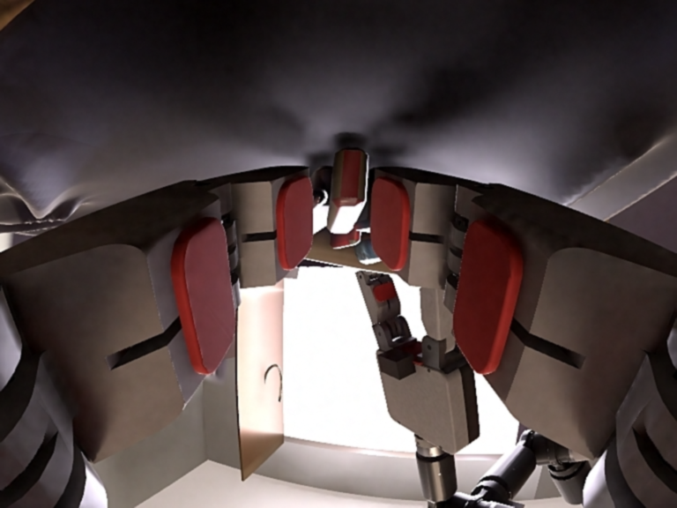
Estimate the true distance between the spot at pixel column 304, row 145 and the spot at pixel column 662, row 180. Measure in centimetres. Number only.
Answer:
21
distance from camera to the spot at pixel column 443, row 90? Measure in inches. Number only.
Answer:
4
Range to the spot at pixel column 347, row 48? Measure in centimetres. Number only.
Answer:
9
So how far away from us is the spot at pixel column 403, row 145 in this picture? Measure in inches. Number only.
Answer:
6
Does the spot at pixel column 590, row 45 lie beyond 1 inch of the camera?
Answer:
yep
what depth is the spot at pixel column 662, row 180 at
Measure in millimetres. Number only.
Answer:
138
